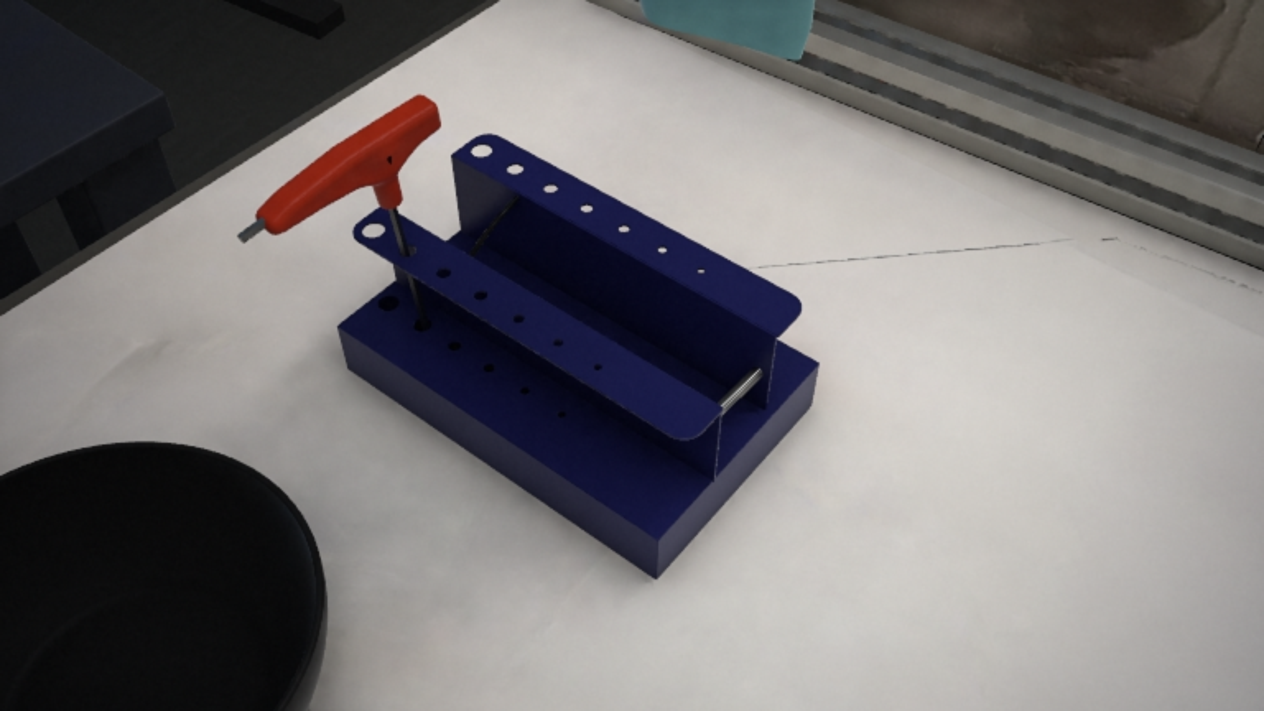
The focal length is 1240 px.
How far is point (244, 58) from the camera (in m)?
2.156
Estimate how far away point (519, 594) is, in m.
0.522
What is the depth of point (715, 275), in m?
0.533
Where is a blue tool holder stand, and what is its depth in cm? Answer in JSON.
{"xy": [593, 339], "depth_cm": 50.9}
